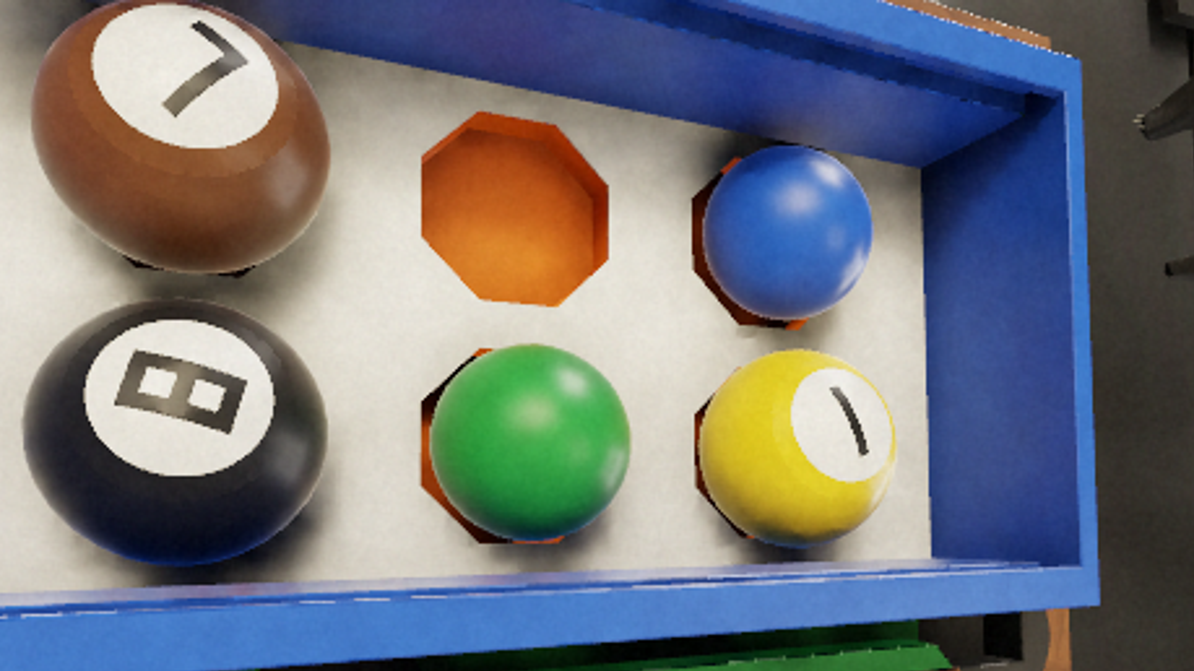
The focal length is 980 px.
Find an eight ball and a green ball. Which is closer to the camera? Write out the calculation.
Eight ball: at (232, 417), depth ~ 11.3 cm
Green ball: at (492, 446), depth ~ 13.3 cm
Depths: 11.3 < 13.3
Closer: eight ball
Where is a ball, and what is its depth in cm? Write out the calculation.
Location: (812, 409)
Edge pixels: (798, 348), (798, 548)
Span in pixels = 548 - 348 = 200 px
Real span ~ 3.3 cm
Depth = focal length * real span / span in pixels = 980 * 3.3 / 200 = 16.2 cm
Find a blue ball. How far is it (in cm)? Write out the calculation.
Location: (776, 266)
Edge pixels: (726, 293), (848, 171)
Span in pixels = sqrt((848 - 726)**2 + (293 - 171)**2) = 173 px
Real span ~ 2.9 cm
Depth = focal length * real span / span in pixels = 980 * 2.9 / 173 = 16.4 cm
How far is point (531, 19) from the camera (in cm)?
13.6
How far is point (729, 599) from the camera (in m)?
0.128
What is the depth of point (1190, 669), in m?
0.423
